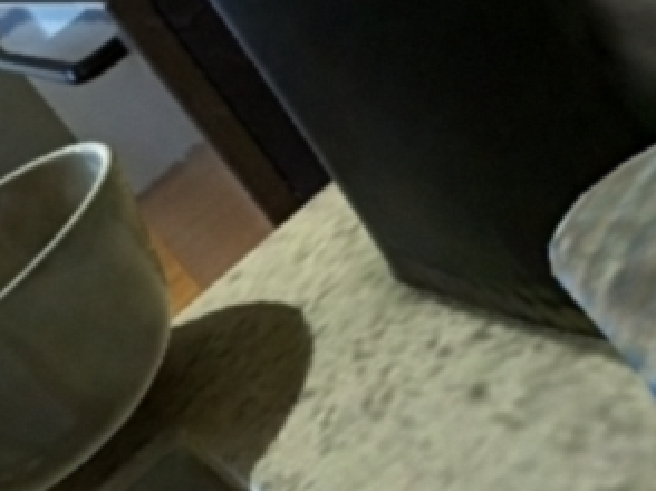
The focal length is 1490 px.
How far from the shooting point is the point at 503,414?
39.9 centimetres

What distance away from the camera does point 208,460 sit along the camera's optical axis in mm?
504

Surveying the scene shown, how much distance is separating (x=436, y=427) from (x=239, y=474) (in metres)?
0.081

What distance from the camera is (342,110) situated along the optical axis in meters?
0.435

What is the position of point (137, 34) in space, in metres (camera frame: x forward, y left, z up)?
(1.419, 0.179, 0.198)

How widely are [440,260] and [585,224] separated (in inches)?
7.87

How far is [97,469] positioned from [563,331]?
0.197 m

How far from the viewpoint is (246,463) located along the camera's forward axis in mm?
467

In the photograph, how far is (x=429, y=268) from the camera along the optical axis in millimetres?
466

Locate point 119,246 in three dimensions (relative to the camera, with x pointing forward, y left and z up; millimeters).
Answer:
(511, 71, -1)

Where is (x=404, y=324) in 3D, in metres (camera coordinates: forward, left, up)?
(0.477, -0.025, -0.025)

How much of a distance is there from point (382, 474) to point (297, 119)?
0.400 feet

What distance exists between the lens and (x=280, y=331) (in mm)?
532

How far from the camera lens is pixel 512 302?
42.6 cm

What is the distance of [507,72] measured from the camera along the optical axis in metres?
0.346

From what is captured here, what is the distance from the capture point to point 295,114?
0.470 meters
